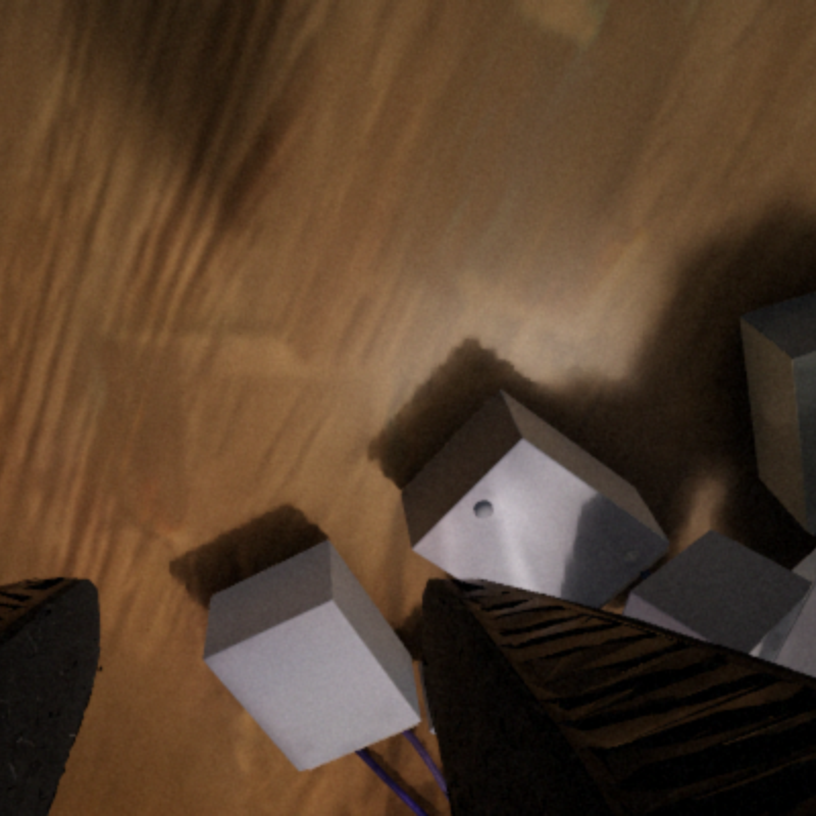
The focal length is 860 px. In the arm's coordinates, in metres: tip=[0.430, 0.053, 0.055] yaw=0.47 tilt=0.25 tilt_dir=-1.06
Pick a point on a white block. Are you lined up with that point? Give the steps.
White block: pixel (282, 672)
Where the gripper would land: (272, 405)
Offset right in the picture ≈ 0.001 m
Offset up in the picture ≈ -0.041 m
Picture right, in the arm's axes = (cos(yaw), sin(yaw)) = (cos(0.47), sin(0.47)) = (0.892, 0.453)
Picture up, in the arm's axes = (-sin(yaw), cos(yaw)) = (-0.453, 0.892)
Move = offset right × picture right + offset up × picture up = 0.001 × (0.892, 0.453) + (-0.041) × (-0.453, 0.892) = (0.019, -0.036) m
Target = tip + move = (0.430, 0.053) + (0.019, -0.036) = (0.449, 0.017) m
Length of the move = √(0.019² + (-0.036)²) = 0.041 m
Lined up (within 0.02 m)? 0.041 ≥ 0.02, so no
